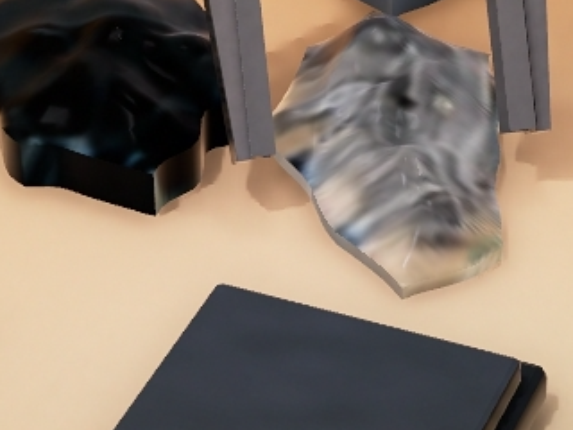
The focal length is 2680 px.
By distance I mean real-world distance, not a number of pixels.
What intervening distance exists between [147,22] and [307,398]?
0.585 feet

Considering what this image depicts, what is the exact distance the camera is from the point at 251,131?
31.16 inches

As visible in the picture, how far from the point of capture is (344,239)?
78.8cm

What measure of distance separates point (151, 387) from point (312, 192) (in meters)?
0.117

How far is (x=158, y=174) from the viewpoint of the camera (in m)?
0.801

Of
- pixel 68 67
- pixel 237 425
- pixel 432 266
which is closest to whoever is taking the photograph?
pixel 237 425

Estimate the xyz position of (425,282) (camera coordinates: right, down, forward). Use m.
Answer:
(0.040, 0.019, 0.772)

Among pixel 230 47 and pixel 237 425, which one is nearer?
pixel 237 425

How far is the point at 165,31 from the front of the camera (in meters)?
0.841

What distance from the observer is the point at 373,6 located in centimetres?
89.4

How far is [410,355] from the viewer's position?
72.0 cm

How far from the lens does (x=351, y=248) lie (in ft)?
2.581

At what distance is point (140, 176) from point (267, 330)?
90 mm

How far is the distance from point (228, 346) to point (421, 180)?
9.5 cm

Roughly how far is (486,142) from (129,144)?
109 mm

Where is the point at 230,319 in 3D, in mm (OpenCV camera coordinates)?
(-15, 29, 734)

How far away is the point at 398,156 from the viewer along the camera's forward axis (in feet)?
2.589

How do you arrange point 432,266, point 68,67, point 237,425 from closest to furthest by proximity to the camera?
point 237,425 → point 432,266 → point 68,67

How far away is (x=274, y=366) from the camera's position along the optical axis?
718 mm

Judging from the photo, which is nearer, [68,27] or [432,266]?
[432,266]

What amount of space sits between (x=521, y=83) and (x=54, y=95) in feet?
0.465

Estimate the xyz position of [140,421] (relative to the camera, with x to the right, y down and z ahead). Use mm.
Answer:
(-38, 54, 701)
